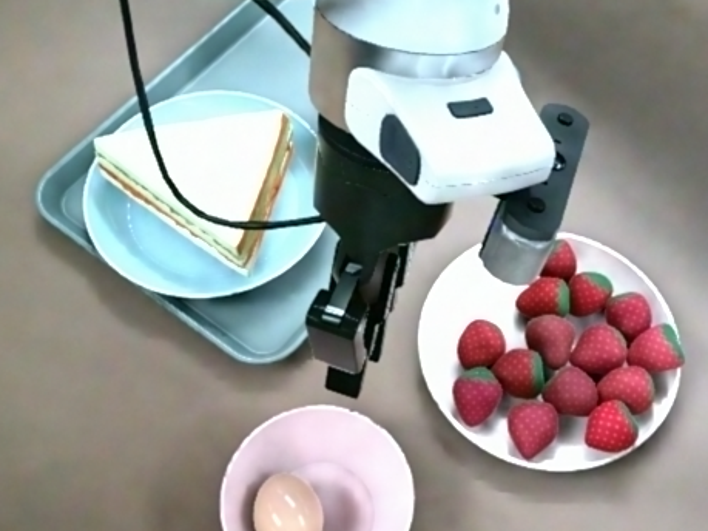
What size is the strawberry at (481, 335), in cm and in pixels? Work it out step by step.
Physical size ≈ 3.4 cm
Opposite edges: (481, 318), (481, 367)
Size in the image = 367 - 318 = 49 px
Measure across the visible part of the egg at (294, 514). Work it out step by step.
Physical size ≈ 4.1 cm
Opposite edges: (254, 514), (322, 514)
Size in the image = 322 - 254 = 68 px
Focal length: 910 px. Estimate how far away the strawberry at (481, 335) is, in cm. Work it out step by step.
Distance = focal length * physical size / size in the image = 910 * 3.4 / 49 = 63.1 cm
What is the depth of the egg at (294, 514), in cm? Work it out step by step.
Distance = focal length * physical size / size in the image = 910 * 4.1 / 68 = 54.9 cm
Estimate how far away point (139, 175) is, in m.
0.64
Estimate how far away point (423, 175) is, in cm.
37.5
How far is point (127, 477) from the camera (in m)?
0.61
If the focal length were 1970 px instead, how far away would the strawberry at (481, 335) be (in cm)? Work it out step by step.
Distance = focal length * physical size / size in the image = 1970 * 3.4 / 49 = 136.7 cm
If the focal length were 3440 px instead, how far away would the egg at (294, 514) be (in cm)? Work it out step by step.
Distance = focal length * physical size / size in the image = 3440 * 4.1 / 68 = 207.4 cm
